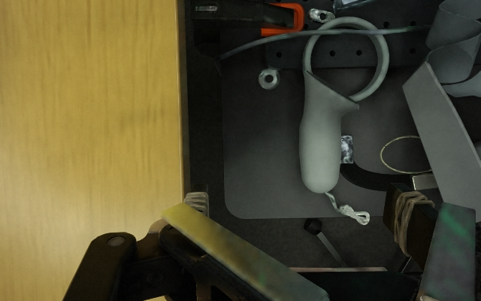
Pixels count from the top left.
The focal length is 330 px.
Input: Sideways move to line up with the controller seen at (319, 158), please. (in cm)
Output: 4.6cm right
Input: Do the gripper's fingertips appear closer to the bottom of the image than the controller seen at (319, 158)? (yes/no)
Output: yes
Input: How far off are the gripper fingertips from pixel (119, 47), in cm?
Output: 12.7cm
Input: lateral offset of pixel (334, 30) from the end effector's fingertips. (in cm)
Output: 6.1cm right
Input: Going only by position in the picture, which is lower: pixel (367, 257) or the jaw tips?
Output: pixel (367, 257)
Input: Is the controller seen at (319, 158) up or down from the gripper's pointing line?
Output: down
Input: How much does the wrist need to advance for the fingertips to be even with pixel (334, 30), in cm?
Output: 15.6cm
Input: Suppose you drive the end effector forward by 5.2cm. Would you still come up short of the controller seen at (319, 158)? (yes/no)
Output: yes
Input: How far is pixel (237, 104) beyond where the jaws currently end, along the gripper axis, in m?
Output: 0.175m
